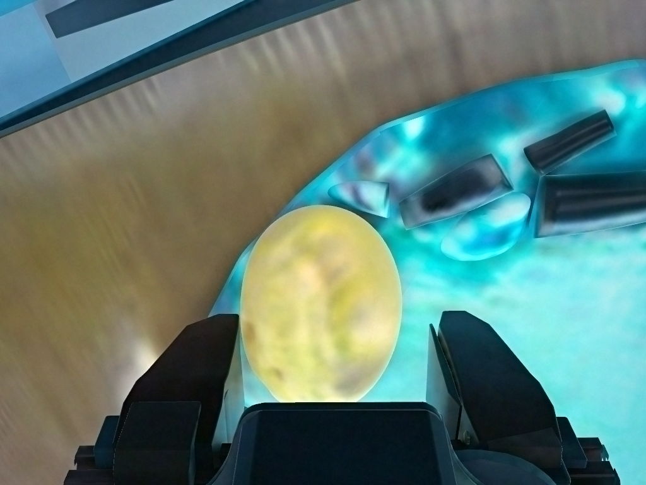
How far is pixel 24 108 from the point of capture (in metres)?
0.243

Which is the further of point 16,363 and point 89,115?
point 16,363

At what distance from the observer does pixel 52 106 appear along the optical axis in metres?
0.243

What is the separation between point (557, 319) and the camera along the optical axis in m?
0.197

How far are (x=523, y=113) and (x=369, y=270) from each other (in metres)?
0.048

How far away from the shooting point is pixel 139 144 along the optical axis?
19.5cm

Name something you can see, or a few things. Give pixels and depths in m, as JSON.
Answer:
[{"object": "yellow potato", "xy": [298, 264], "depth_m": 0.163}]

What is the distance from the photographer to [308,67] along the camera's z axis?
18.6 cm

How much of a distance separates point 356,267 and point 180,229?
63mm

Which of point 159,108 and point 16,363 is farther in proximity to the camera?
point 16,363

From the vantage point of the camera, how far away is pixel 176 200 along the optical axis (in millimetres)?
201

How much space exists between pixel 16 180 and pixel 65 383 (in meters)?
0.064

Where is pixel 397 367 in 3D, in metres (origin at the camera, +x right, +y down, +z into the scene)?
(0.020, 0.033, 0.201)

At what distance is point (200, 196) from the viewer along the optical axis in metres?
0.201

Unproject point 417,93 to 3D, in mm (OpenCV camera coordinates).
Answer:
(24, -37, 188)

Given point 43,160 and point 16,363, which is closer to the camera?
point 43,160

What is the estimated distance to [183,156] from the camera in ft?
0.644

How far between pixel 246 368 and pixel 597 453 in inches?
3.73
